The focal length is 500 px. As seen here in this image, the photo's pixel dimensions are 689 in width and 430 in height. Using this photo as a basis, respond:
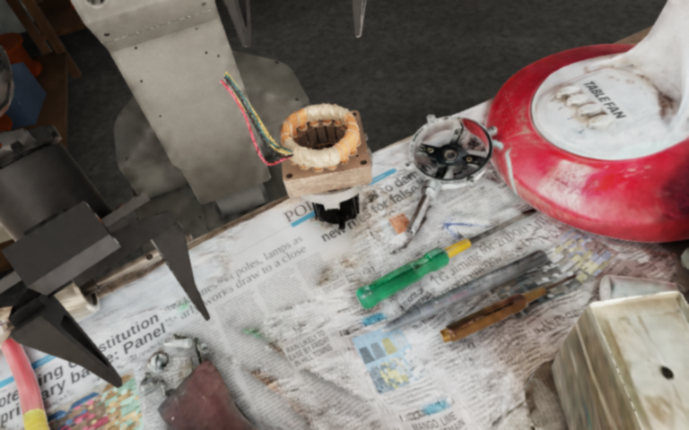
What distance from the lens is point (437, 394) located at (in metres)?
0.368

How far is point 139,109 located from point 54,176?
0.981 m

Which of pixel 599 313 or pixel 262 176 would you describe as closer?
pixel 599 313

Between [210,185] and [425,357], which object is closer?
[425,357]

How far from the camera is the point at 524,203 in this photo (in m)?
0.468

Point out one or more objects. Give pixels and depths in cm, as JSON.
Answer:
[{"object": "grey knurled punch", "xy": [539, 255], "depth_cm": 41.6}, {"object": "amber screwdriver", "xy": [488, 314], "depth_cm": 38.5}, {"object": "wound stator", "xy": [344, 165], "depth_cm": 41.4}, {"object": "green handled screwdriver", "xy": [363, 296], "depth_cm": 40.8}, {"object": "red handled pliers", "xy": [21, 379], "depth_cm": 40.1}]

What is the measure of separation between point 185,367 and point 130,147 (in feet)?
2.899

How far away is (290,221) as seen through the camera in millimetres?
492

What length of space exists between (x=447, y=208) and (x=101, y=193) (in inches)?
57.94

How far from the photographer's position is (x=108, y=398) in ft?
1.314

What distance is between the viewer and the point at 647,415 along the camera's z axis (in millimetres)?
247

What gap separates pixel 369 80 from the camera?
1832 mm

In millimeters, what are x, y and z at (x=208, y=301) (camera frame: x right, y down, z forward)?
(-122, 78, 446)

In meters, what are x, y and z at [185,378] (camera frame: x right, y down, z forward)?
(-0.129, 0.133, 0.402)

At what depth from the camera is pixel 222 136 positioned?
0.978m

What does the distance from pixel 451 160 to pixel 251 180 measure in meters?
0.672

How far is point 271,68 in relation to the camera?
4.191ft

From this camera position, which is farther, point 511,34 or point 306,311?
point 511,34
